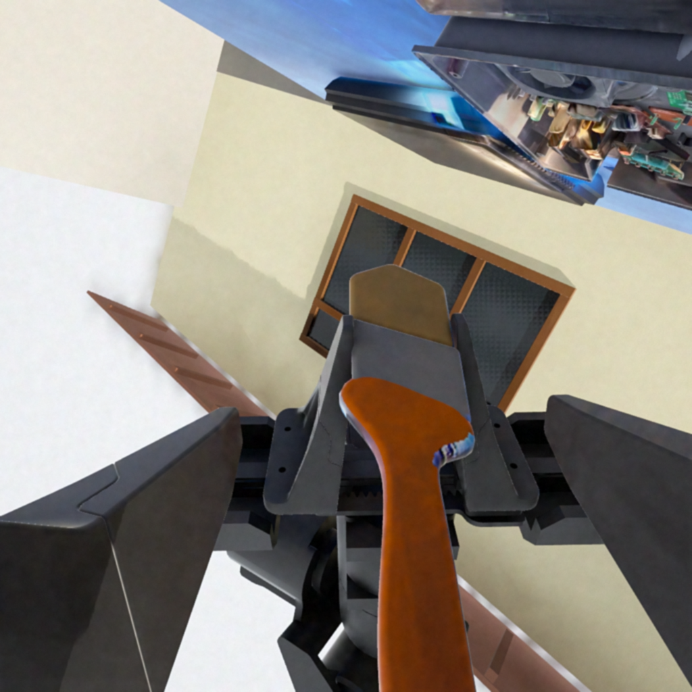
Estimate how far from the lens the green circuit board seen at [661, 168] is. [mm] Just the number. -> 436
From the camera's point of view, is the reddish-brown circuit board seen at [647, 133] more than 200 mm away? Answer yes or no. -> yes
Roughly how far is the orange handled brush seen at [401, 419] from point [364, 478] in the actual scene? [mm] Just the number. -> 74
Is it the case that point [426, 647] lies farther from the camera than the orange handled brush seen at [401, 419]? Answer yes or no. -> no
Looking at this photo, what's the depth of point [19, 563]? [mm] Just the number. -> 45
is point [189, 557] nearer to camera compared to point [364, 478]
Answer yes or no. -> yes
